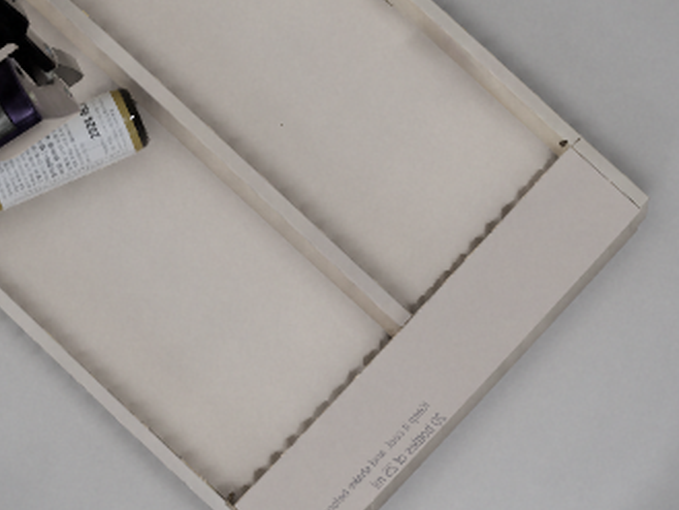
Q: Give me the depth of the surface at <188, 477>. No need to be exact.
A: approximately 1.3 m
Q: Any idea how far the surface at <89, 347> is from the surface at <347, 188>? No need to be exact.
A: approximately 0.1 m
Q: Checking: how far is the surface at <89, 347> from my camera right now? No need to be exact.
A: approximately 1.3 m
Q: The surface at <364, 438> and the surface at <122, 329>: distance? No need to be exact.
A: approximately 0.1 m
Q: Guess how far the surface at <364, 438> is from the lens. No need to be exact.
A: approximately 1.3 m
